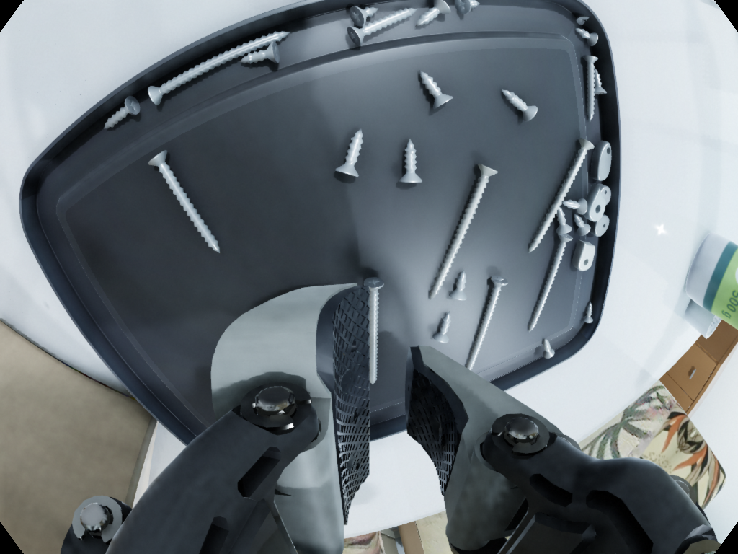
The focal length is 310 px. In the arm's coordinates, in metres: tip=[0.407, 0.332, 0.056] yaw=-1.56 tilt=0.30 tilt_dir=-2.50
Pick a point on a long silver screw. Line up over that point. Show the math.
Long silver screw: pixel (446, 265)
Going straight down, the gripper lands at: (376, 332)
Gap right in the image: about 0.023 m
Gap up in the image: about 0.024 m
Image right, in the arm's axes = (cos(yaw), sin(yaw)) = (cos(-1.56), sin(-1.56)) = (0.011, -1.000)
Image up, in the arm's axes = (-sin(yaw), cos(yaw)) = (1.000, 0.011)
Move = gap right * image right + gap up * image up = 0.023 * (0.011, -1.000) + 0.024 * (1.000, 0.011) = (0.024, -0.023) m
Target = tip + move = (0.407, 0.332) + (0.024, -0.023) = (0.431, 0.309) m
Distance to move = sqrt(0.024^2 + (-0.023)^2) = 0.033 m
Lined up already (within 0.02 m)? 0.033 >= 0.02, so no
